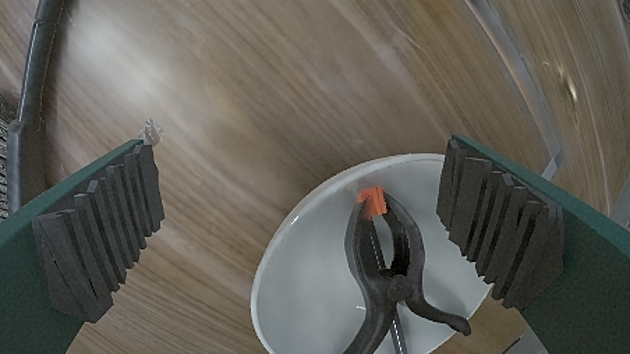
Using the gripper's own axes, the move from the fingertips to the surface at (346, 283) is 3 centimetres to the right, 11 centimetres down and 8 centimetres forward.
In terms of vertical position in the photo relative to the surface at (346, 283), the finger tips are further up.
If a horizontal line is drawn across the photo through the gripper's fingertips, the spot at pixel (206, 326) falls below it.
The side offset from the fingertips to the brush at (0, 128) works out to 17 centimetres to the left.
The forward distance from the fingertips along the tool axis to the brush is 4 centimetres.
